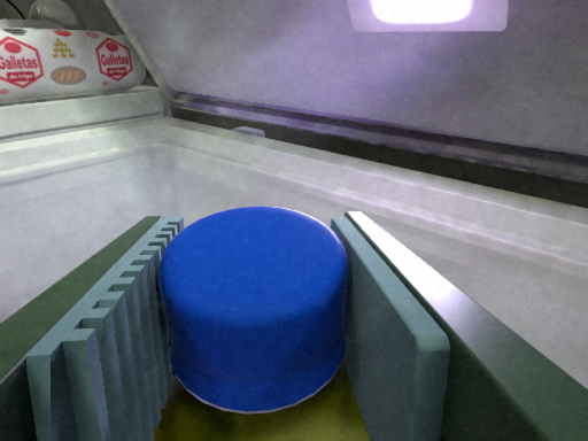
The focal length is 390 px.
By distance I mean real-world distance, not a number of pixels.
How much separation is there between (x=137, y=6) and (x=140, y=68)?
0.173m

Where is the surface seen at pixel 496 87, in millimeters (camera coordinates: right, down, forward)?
(156, -102, 302)

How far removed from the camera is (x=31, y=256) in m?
0.526

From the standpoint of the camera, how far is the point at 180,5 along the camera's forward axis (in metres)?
0.445

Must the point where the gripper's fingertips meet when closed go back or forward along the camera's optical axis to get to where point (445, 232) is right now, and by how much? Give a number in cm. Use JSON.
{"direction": "forward", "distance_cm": 28.3}

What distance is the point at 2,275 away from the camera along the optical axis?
1.659ft

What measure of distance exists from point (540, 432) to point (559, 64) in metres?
0.314

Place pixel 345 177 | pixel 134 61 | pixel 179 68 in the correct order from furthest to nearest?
pixel 134 61, pixel 179 68, pixel 345 177

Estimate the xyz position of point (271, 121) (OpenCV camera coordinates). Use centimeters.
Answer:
(-3.1, -13.6, 53.5)

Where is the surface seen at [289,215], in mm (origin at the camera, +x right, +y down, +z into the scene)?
(-1, -1, 70)

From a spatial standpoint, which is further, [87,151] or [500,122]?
[87,151]

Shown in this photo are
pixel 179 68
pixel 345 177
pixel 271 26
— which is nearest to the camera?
pixel 271 26

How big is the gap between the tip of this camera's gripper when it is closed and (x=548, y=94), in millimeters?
297

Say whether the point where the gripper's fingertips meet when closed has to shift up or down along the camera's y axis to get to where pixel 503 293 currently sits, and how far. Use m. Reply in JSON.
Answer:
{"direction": "down", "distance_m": 0.054}

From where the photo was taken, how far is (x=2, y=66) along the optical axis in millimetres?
506

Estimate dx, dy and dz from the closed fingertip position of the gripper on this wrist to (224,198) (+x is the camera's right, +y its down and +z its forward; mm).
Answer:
(-93, -43, 487)

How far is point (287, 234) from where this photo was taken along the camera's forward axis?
64 mm

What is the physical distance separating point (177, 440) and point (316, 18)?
361mm

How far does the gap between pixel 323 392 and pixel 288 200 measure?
1.377 feet

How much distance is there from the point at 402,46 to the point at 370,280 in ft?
1.052

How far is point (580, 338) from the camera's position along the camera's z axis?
0.318 meters

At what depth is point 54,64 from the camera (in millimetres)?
551

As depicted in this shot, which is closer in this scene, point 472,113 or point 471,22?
point 471,22

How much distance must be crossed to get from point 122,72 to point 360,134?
418mm

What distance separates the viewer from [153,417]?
55 millimetres

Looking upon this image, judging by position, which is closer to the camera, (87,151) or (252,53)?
(252,53)

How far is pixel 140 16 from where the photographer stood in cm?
50.9
